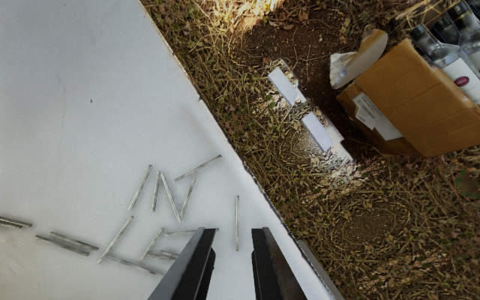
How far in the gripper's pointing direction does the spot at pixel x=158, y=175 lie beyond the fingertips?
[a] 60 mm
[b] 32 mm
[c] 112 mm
[b]
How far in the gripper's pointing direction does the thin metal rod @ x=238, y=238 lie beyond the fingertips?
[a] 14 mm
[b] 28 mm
[b]
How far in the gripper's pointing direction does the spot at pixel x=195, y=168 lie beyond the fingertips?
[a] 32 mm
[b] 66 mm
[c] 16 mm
[a]
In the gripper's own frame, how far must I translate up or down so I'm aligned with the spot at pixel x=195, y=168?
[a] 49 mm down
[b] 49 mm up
[b]
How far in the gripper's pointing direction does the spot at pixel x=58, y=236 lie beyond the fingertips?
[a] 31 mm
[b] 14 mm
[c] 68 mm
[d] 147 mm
[a]
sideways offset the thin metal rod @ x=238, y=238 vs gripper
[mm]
3 mm right
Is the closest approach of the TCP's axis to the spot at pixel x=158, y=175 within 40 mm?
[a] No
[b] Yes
[a]
